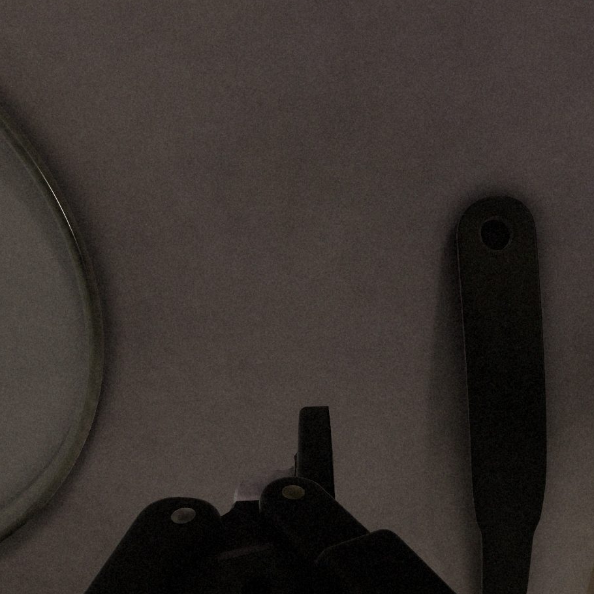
> Next, the distance between the spot at (318, 159) and the spot at (247, 380). (in cm)
approx. 8.8 centimeters
> Measure how far the black spoon located at (508, 339) and the spot at (518, 100) are from each other. (in cm)
approx. 7.9 centimeters
> Estimate the camera's range to the black spoon located at (508, 339). (in cm)
approx. 22.5 centimeters
> How far is the spot at (45, 144) to the spot at (276, 27), in cm?
approx. 8.6 centimeters
> Range to the spot at (297, 369), in cm?
approx. 25.3 centimeters
> How far do you reckon the spot at (521, 418) is from the spot at (297, 369), in cm?
approx. 8.1 centimeters
> How far away from the viewer does the spot at (518, 100) sit, in cm?
approx. 21.7 centimeters
> Along the viewing direction, how far away is the spot at (318, 159), in cm?
approx. 22.3 centimeters
